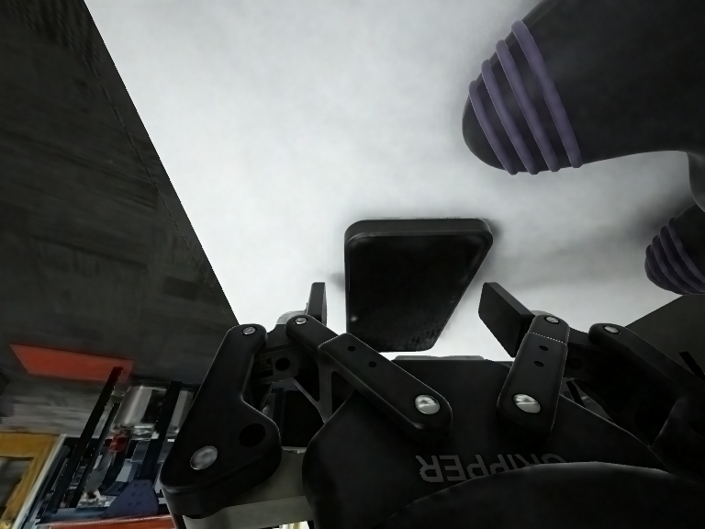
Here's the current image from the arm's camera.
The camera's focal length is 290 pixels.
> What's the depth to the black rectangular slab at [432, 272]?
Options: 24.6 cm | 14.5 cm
14.5 cm
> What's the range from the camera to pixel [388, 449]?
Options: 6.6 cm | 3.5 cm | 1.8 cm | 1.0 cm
6.6 cm
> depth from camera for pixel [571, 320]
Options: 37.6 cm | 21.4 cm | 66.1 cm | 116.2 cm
21.4 cm
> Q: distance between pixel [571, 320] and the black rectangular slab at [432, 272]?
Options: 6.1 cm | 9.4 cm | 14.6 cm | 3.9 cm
14.6 cm
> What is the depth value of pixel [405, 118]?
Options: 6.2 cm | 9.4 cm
9.4 cm
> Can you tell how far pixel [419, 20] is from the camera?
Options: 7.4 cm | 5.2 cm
7.4 cm
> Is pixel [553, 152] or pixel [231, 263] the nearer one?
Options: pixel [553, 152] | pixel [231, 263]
pixel [553, 152]
